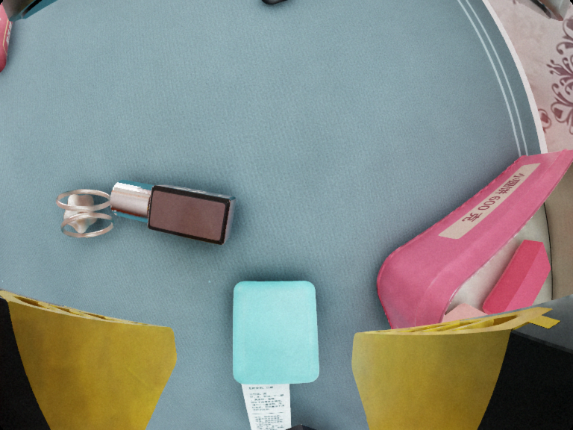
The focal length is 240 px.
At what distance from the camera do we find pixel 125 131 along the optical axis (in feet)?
0.351

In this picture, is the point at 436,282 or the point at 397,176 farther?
the point at 397,176

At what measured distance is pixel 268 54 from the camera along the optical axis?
10.8 cm

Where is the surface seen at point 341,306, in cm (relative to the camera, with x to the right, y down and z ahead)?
(3.1, 5.1, 12.8)

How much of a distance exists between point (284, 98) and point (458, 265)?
10.8cm

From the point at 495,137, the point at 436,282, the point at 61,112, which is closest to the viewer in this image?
the point at 436,282

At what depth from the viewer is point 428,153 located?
0.122 m

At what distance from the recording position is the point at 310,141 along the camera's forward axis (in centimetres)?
11.6

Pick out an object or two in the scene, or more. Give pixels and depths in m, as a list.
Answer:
- turquoise rounded block [273,344]: 0.098 m
- brown small bottle [174,204]: 0.095 m
- metallic looped ornament [76,208]: 0.081 m
- red long block [505,298]: 0.111 m

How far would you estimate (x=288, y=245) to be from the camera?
0.121 meters

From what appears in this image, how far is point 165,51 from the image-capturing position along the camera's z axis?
102mm

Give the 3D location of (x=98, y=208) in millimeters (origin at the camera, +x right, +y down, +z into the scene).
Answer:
(-87, -3, 91)

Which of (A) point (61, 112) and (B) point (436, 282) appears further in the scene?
(A) point (61, 112)

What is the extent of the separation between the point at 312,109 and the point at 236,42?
0.181 feet

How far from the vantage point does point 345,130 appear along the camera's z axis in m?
0.116

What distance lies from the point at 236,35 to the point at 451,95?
13.4 cm

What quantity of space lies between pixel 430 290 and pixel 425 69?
0.419ft

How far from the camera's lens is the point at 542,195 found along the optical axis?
0.235 feet
